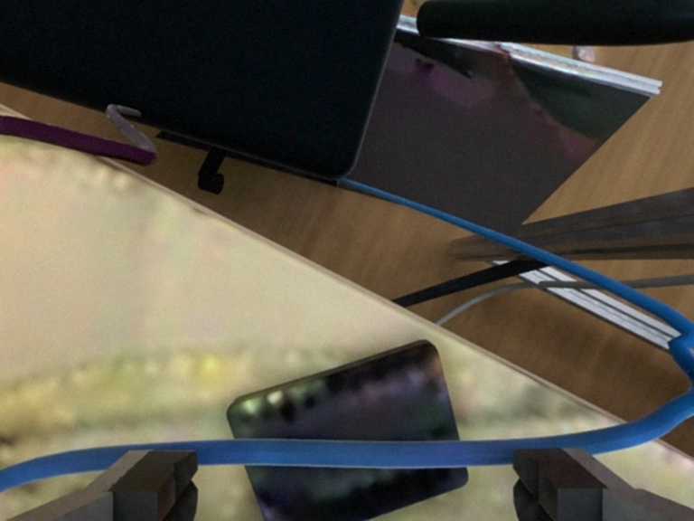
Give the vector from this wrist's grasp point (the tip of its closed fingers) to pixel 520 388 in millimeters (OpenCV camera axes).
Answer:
(51, -13, 22)

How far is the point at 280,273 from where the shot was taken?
0.349 feet

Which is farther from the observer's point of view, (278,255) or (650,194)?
(650,194)

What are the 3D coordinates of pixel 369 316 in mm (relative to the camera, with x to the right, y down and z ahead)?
(7, 17, 106)

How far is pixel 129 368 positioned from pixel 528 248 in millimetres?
193

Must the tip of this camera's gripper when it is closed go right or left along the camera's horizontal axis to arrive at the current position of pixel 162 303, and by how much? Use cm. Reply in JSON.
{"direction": "left", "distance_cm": 5.9}

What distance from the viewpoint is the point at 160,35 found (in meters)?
0.379

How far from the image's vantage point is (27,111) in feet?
2.732

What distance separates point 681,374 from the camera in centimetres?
82.0

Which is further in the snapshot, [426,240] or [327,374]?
[426,240]

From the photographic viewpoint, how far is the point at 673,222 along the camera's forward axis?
0.248m

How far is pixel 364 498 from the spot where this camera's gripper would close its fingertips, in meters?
0.022

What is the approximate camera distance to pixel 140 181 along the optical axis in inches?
4.23

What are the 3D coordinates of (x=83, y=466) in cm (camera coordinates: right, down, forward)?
(-7.0, 5.5, 9.1)

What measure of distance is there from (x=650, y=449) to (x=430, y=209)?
200 millimetres

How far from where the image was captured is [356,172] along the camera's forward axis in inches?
31.95

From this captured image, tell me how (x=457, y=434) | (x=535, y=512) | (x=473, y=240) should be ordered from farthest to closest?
(x=473, y=240)
(x=457, y=434)
(x=535, y=512)

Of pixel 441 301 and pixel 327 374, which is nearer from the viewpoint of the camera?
pixel 327 374

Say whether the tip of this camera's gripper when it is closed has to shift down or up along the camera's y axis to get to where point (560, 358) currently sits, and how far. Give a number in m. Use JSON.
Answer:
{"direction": "down", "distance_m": 0.182}

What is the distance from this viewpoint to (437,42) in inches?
31.99

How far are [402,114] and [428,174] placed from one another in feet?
0.506

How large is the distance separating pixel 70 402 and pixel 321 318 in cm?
8.2

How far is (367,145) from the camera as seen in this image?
0.812 meters

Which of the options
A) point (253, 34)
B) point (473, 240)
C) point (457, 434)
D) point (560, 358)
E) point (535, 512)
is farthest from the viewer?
point (560, 358)

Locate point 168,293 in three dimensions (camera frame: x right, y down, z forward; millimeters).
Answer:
(-55, 10, 107)

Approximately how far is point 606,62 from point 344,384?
108.7 cm

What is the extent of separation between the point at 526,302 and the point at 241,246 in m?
0.860
